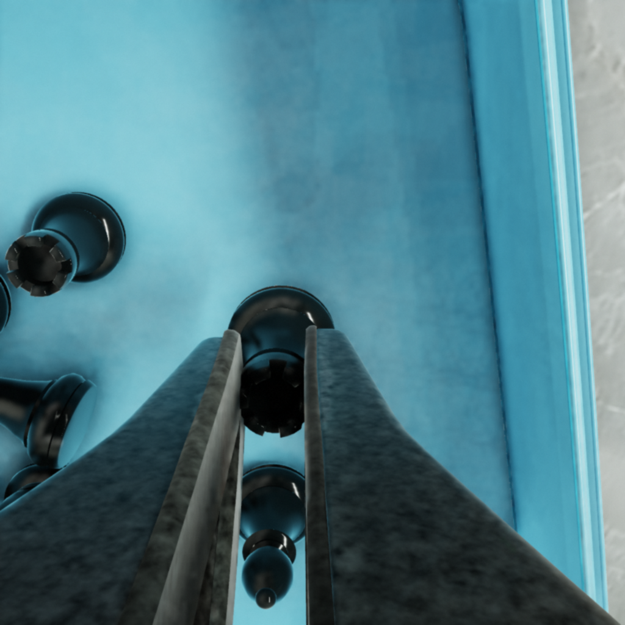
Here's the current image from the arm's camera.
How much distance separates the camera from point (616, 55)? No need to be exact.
It's roughly 6in from the lens.
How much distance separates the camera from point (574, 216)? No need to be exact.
It's roughly 4in from the lens.
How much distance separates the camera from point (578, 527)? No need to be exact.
It's roughly 4in from the lens.
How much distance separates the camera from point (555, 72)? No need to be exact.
It's roughly 3in from the lens.
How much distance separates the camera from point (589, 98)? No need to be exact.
It's roughly 6in from the lens.
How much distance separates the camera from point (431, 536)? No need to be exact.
It's roughly 2in from the lens.
